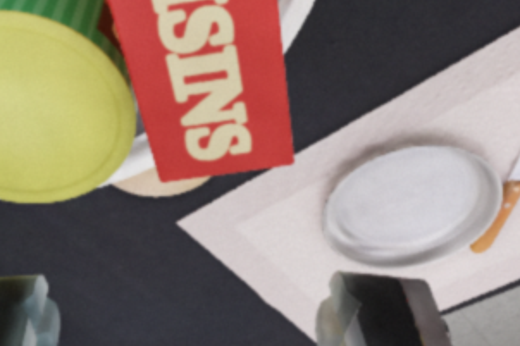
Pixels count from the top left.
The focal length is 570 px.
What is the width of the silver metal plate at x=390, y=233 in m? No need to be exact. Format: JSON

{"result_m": 0.16}

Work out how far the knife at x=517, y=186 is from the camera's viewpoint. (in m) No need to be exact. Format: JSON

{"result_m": 0.53}

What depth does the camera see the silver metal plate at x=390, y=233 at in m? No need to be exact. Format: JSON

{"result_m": 0.58}

